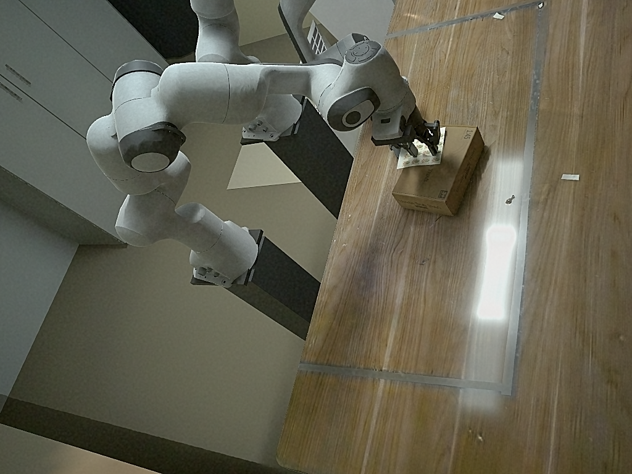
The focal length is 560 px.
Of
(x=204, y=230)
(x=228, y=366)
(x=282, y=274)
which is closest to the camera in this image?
(x=204, y=230)

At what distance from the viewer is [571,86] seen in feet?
4.29

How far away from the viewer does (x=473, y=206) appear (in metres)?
1.29

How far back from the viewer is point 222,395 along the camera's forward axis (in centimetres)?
250.1

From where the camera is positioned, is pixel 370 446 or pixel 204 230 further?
pixel 204 230

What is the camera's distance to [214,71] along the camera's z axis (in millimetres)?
987

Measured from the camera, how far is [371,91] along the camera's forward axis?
1.10 meters

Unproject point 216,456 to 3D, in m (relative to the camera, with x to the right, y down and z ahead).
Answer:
(-0.421, 0.926, 2.363)

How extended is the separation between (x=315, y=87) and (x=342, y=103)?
0.10 m

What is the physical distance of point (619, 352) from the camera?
99.2 centimetres

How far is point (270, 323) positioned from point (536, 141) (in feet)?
5.21

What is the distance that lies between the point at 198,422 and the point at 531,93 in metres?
1.94

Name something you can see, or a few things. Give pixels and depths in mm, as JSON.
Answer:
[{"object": "brown cardboard box", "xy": [439, 182], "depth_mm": 1278}]

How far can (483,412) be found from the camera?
1.06 m

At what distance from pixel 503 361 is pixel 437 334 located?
0.489ft

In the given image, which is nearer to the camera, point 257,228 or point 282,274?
point 282,274

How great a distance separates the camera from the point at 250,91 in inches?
39.73

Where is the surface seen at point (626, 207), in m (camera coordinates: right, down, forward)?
(0.615, -0.058, 1.108)
